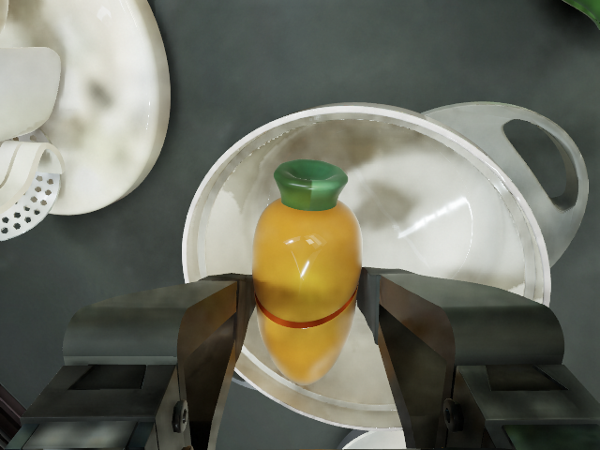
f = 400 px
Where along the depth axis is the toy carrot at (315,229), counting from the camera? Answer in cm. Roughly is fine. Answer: The toy carrot at (315,229) sits about 11 cm away.
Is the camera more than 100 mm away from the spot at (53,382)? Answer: No
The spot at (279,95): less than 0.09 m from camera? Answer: No
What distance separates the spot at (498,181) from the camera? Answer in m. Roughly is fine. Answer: The spot at (498,181) sits about 0.11 m away.
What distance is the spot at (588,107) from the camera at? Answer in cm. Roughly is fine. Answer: 14 cm.
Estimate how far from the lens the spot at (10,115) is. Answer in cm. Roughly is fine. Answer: 15 cm.
